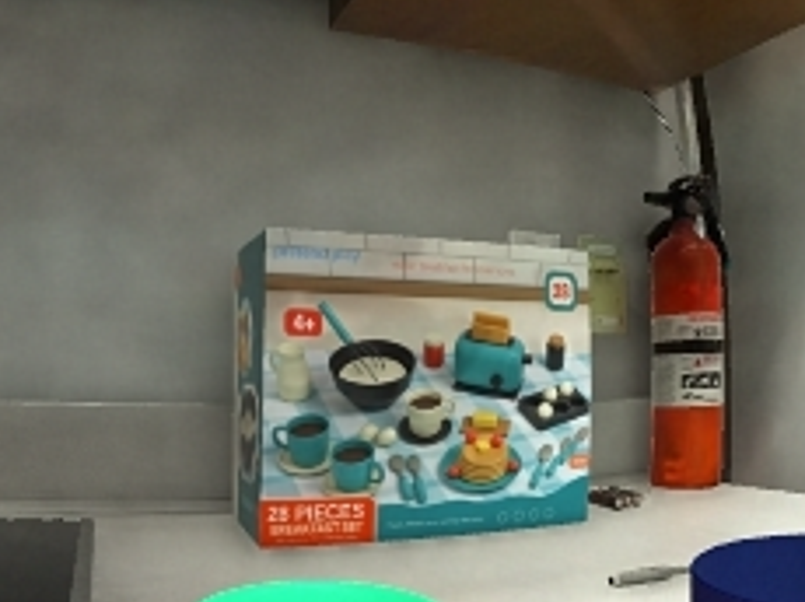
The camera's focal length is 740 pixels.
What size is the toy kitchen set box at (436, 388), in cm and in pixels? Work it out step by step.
Physical span ≈ 30.0 cm
Edge pixels: (234, 388), (590, 388)
Apparent span = 590 - 234 = 356 px
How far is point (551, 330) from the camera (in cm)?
59.0
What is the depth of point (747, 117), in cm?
78.8
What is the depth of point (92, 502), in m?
0.64
